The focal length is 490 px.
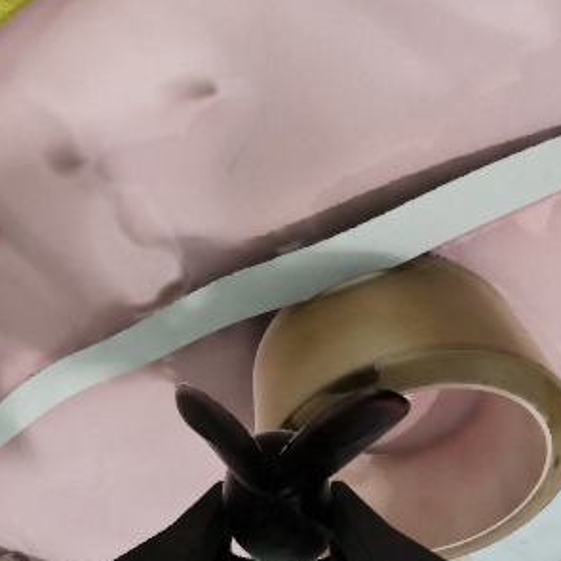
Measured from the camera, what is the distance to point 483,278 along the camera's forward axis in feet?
0.478

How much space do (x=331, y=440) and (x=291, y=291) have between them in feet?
0.198

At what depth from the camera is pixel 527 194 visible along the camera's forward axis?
0.129 m

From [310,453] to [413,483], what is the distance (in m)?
0.106

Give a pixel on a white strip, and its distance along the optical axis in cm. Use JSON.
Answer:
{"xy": [478, 196], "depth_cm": 12.9}

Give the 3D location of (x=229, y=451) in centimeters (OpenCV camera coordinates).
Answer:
(-1.0, 3.2, 8.6)

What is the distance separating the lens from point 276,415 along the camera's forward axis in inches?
4.75

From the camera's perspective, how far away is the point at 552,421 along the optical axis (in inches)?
4.49

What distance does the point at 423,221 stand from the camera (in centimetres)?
13.1

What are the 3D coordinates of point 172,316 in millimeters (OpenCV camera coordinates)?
(-34, 11, 150)

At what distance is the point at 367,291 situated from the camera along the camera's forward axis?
0.130m

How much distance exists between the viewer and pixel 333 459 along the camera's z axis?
3.50 inches

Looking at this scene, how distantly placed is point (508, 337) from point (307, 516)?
66mm

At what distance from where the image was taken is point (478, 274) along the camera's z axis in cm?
14.5

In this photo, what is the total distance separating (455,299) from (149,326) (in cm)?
9.4
